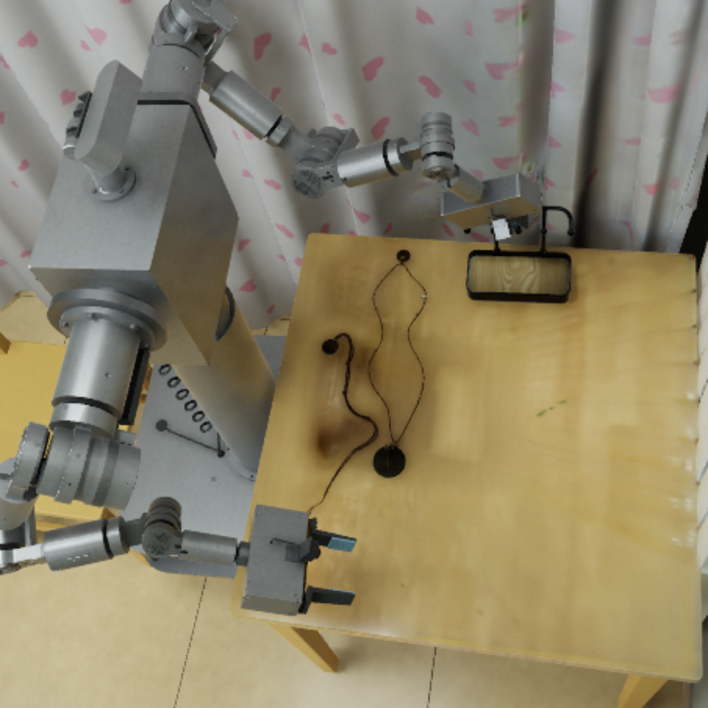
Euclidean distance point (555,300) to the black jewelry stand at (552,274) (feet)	0.2
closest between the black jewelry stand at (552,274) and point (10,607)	black jewelry stand at (552,274)
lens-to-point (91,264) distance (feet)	4.4
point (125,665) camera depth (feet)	8.3
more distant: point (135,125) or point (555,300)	point (555,300)
